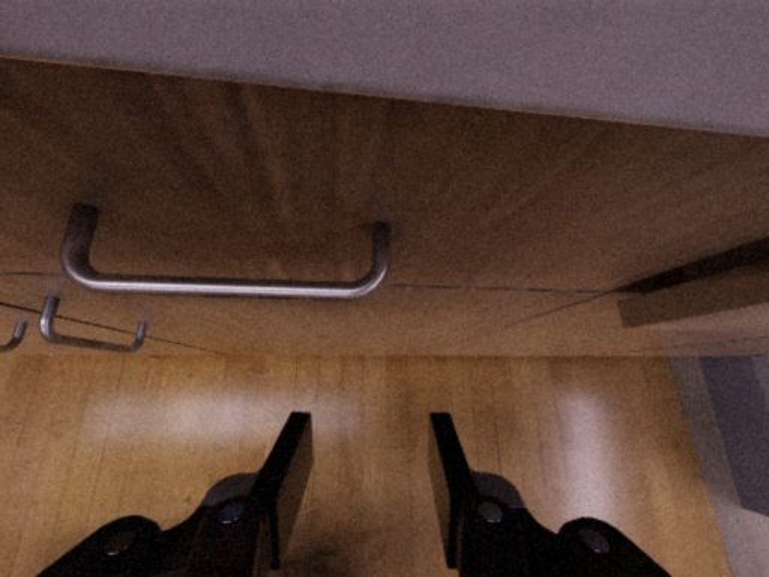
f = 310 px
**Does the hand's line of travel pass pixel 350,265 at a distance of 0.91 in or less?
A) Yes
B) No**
B

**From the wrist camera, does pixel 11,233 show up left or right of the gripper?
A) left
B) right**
A

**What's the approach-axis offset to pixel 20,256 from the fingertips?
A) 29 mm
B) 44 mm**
B

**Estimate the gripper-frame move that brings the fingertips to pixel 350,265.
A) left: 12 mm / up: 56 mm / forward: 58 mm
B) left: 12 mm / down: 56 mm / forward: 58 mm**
A

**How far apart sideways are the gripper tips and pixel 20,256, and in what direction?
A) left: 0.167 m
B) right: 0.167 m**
A

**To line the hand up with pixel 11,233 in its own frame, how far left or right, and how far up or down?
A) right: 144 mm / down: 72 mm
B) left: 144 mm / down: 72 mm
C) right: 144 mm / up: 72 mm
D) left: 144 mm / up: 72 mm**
D

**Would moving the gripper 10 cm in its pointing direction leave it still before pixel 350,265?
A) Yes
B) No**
B

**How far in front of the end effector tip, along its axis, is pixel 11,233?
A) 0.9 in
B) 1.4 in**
A

